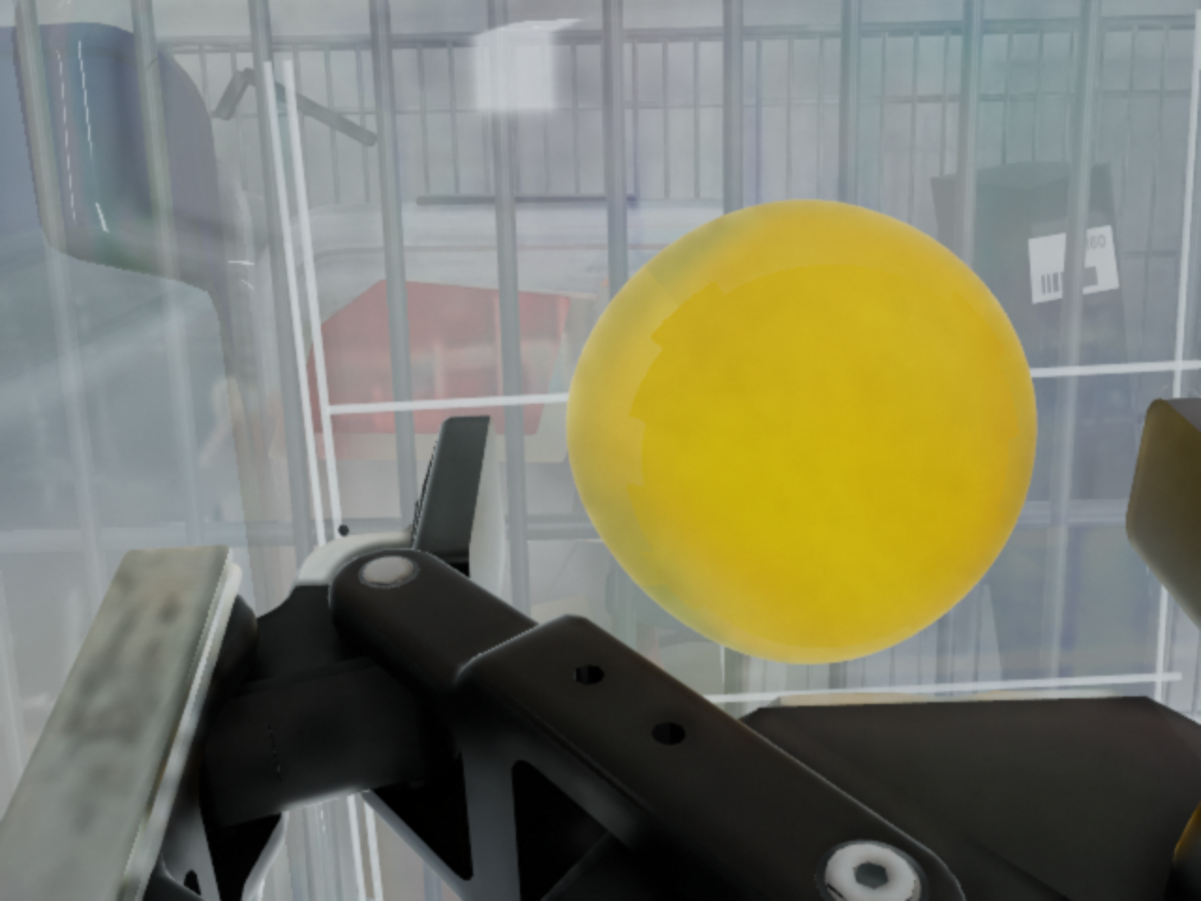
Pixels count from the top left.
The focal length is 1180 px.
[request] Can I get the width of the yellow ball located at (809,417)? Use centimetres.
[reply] 6.2 cm wide.
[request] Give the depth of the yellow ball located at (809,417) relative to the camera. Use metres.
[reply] It's roughly 0.144 m from the lens.
